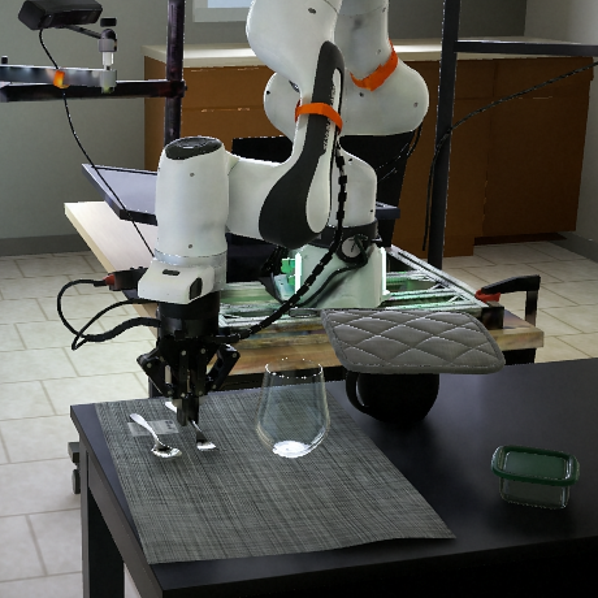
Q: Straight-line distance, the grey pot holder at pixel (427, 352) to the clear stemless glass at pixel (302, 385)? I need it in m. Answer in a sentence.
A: Going straight from the grey pot holder at pixel (427, 352) to the clear stemless glass at pixel (302, 385) covers 0.19m.
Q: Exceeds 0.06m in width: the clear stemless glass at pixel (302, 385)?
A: yes
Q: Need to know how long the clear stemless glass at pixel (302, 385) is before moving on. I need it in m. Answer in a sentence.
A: Measured along its longest side, the clear stemless glass at pixel (302, 385) is about 0.12m.
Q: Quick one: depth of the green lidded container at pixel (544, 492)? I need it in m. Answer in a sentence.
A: The estimated depth of the green lidded container at pixel (544, 492) from the camera is 1.31m.
